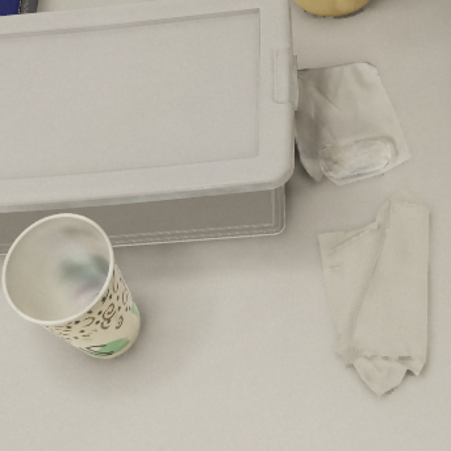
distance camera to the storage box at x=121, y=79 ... 66.4 cm.
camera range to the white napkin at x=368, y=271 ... 66.5 cm.
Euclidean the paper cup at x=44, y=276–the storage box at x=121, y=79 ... 17.3 cm.
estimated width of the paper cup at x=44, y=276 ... 8.1 cm.
